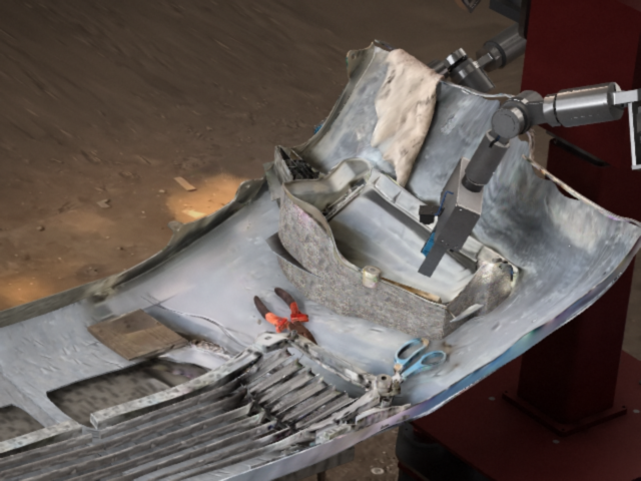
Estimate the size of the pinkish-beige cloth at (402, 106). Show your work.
Actual span ~ 18.8 cm
Endpoints: (386, 161), (417, 59)
Apparent span = sqrt((417 - 386)**2 + (161 - 59)**2) = 107 px
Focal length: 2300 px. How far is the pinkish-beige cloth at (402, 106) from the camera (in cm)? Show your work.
Depth = focal length * actual span / apparent span = 2300 * 18.8 / 107 = 404.1 cm
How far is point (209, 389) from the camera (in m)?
3.72
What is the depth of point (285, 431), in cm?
364.7
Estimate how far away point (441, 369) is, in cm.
379.4
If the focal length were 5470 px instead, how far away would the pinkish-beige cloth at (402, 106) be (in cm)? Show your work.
Depth = focal length * actual span / apparent span = 5470 * 18.8 / 107 = 961.1 cm
